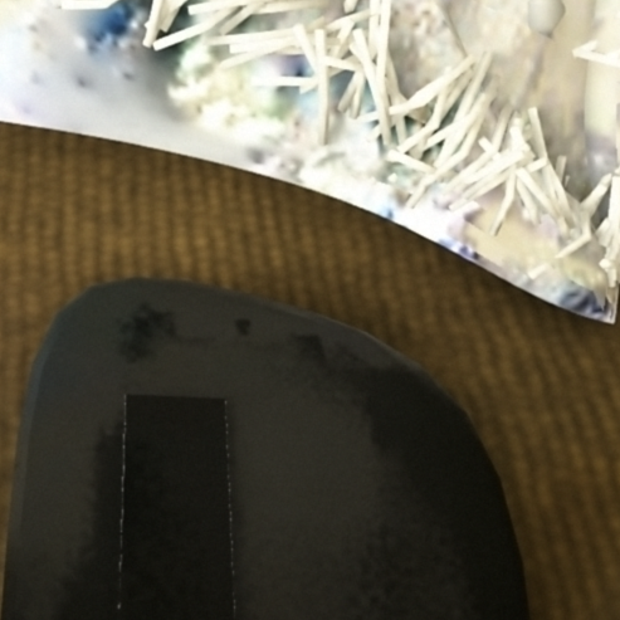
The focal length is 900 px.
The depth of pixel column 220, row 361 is 141 millimetres.
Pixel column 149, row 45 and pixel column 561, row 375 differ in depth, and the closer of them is pixel column 149, row 45.
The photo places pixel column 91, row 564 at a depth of 118 millimetres.
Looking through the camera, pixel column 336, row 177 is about 160 millimetres away.
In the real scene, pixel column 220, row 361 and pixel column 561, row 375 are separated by 72 millimetres, point to point.
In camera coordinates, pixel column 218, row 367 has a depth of 140 millimetres.
